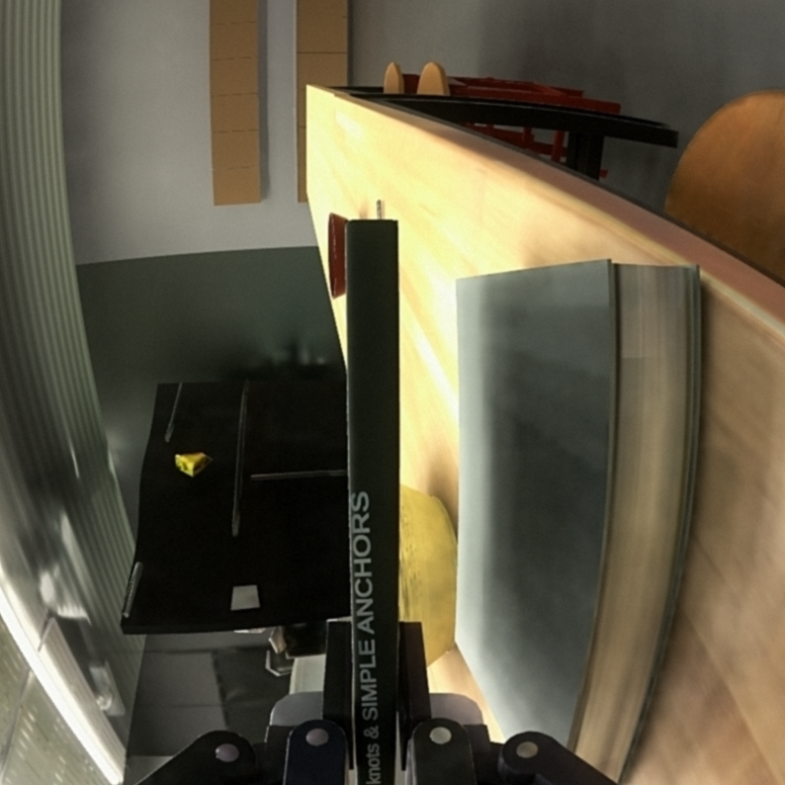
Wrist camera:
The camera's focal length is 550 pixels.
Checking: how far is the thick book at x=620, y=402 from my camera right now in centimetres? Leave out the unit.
14.5

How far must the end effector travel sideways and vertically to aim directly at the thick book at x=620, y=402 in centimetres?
right by 7.0 / up by 6.7

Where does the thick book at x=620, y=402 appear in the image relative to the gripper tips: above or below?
above

